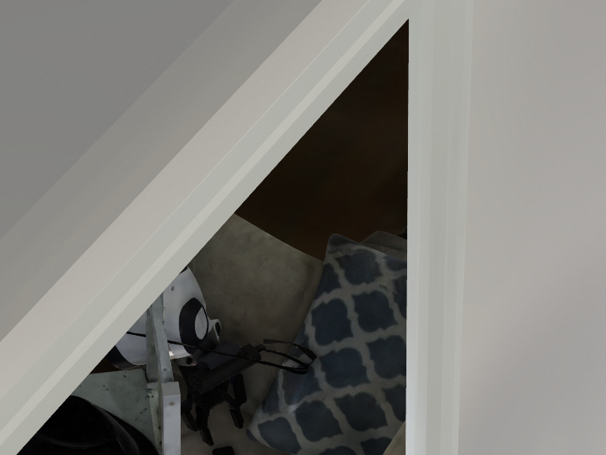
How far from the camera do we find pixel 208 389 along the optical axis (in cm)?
415.4

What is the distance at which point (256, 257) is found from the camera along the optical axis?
4.33 meters

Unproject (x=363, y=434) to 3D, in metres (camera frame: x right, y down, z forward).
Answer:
(0.108, 0.368, 4.160)

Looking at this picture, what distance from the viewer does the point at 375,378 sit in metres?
4.15

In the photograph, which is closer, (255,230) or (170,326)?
(170,326)

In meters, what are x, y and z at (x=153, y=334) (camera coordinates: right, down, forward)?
(-0.247, 0.177, 3.863)

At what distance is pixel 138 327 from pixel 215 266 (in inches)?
11.79

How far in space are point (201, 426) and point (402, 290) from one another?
44.6 centimetres

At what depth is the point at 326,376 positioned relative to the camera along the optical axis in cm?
418.8

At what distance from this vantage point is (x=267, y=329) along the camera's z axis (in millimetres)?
4296

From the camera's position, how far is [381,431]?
4.15 m

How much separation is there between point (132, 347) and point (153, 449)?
22.3cm

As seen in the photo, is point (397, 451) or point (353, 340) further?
point (353, 340)

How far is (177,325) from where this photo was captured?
160.37 inches

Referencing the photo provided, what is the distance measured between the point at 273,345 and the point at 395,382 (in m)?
0.27

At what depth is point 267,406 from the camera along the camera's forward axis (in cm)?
425.5

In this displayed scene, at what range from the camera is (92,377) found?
406.0 centimetres

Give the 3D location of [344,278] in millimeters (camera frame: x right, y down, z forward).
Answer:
(75, 93, 4250)

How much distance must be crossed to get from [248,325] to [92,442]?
563 millimetres

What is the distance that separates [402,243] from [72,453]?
2.838ft
